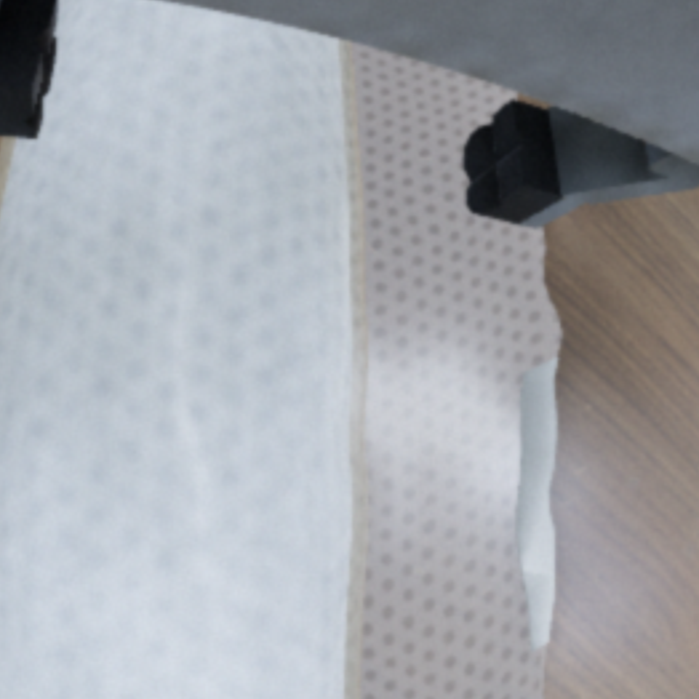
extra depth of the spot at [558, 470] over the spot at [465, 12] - 0.21 meters.
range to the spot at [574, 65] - 0.06 meters.
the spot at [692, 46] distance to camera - 0.05 meters.
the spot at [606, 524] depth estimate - 0.26 meters.
